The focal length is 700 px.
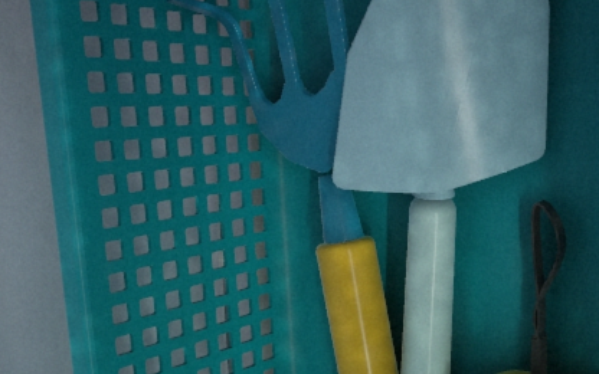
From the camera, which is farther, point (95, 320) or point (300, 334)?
point (300, 334)

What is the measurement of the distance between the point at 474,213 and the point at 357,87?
0.069 meters

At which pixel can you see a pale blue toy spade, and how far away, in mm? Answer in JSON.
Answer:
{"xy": [441, 88], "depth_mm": 239}

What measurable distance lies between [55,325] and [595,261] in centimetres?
23.1

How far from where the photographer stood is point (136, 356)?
28.3 cm

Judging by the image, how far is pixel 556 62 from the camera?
0.799 feet

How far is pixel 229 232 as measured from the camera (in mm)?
309

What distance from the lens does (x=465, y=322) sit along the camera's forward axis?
0.277 m

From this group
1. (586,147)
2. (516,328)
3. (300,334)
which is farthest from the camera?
(300,334)

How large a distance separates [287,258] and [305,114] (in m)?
0.081

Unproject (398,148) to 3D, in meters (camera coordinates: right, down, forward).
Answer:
(0.035, -0.013, 0.249)

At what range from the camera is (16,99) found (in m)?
0.297

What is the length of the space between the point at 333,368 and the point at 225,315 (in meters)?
0.085

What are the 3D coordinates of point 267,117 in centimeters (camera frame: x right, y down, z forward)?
(-1.4, -3.0, 30.1)

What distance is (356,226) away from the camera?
11.24 inches

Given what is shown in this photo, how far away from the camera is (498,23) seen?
0.769 feet

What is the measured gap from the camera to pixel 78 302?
0.883 feet

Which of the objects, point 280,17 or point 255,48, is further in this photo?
point 255,48
